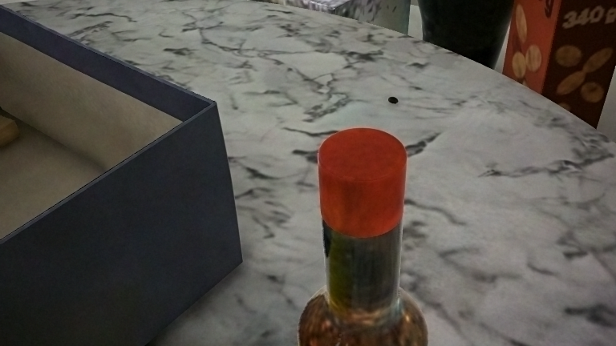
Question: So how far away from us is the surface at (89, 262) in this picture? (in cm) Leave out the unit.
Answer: 26.7

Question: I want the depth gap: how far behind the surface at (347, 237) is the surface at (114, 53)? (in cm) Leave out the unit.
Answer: 43.1

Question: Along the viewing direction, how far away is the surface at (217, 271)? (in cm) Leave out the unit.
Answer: 35.4

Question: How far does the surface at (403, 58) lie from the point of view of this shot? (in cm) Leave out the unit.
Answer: 57.6

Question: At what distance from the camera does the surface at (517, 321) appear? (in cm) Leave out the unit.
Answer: 33.7

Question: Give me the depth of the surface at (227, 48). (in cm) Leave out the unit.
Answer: 60.6

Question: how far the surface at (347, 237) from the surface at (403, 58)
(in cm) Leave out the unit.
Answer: 42.8

